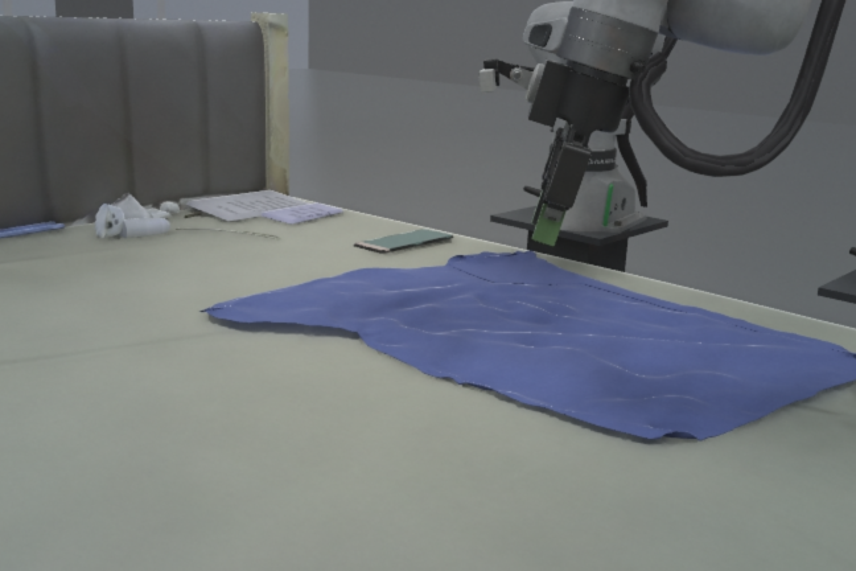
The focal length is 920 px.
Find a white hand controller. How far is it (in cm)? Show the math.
Location: (110, 228)
Endpoints: (96, 220), (166, 220)
Apparent size = 166 - 96 = 70 px
Actual size ≈ 11.4 cm
Depth = focal length * actual size / apparent size = 920 * 11.4 / 70 = 149.8 cm
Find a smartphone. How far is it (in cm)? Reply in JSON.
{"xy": [391, 246], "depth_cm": 152.3}
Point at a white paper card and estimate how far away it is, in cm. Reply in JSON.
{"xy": [226, 209], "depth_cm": 173.1}
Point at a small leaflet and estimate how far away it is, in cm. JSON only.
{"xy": [292, 214], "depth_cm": 172.7}
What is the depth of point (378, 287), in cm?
130.1
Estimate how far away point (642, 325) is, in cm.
118.2
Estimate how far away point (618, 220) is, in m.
1.682
